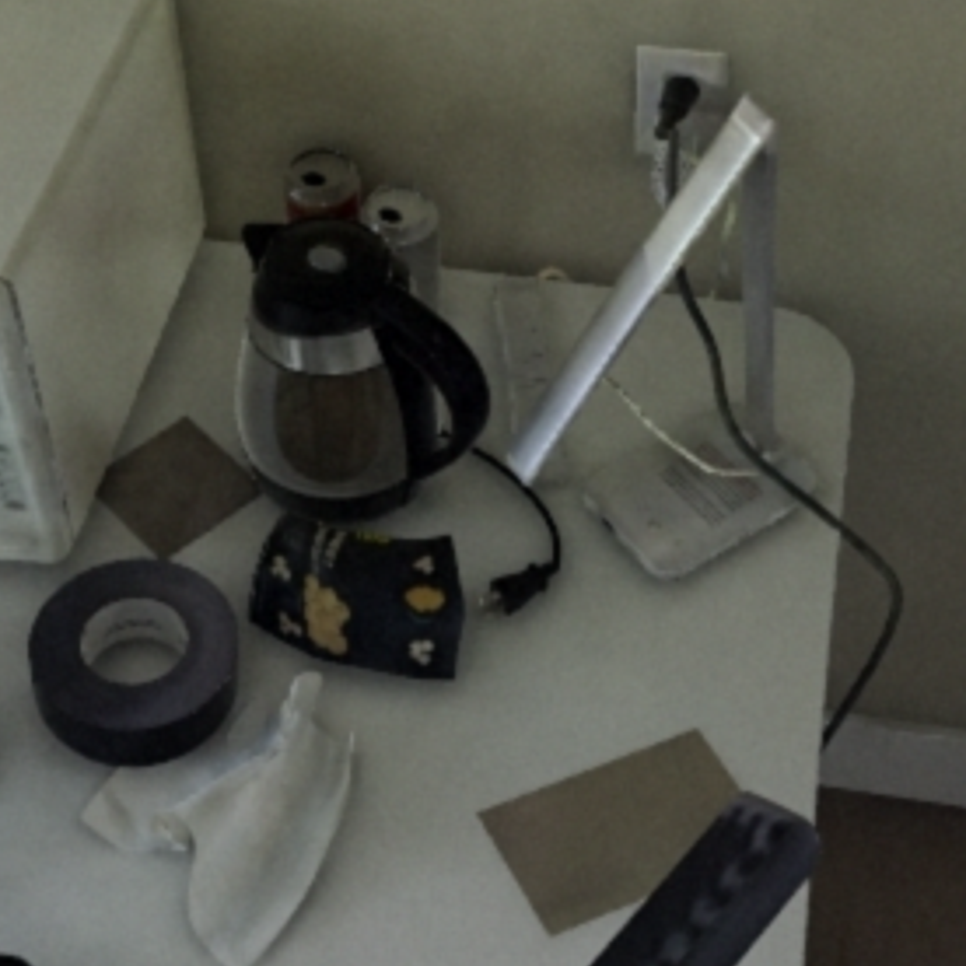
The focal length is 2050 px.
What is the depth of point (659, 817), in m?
1.42
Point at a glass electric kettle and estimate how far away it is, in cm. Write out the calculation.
Location: (330, 432)
Opposite edges: (362, 224), (362, 517)
Apparent size = 517 - 224 = 293 px
True size ≈ 23.6 cm
Depth = focal length · true size / apparent size = 2050 · 23.6 / 293 = 165.1 cm
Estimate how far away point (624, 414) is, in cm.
168.5
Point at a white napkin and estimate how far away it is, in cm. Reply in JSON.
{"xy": [250, 866], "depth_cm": 140.4}
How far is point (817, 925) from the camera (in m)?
2.16
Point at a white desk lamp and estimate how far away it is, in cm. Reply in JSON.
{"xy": [624, 302], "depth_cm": 142.7}
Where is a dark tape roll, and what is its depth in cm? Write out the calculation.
Location: (194, 698)
Opposite edges: (31, 669), (237, 655)
Apparent size = √((237 - 31)² + (669 - 655)²) = 206 px
True size ≈ 14.7 cm
Depth = focal length · true size / apparent size = 2050 · 14.7 / 206 = 146.3 cm
